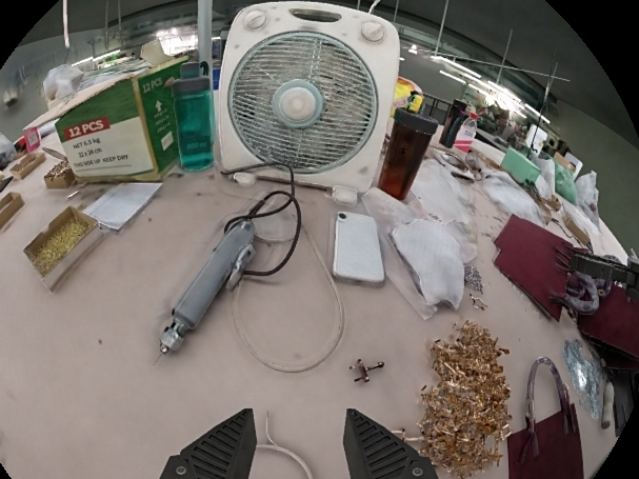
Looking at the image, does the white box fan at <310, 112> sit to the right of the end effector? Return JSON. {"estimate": true}
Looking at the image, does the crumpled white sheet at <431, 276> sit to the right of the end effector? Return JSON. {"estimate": true}
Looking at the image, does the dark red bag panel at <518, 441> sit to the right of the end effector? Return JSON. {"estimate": true}
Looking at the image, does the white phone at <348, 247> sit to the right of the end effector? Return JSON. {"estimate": true}
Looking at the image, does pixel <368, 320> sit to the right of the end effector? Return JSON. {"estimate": true}
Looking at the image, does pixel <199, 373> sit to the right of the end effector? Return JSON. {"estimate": false}
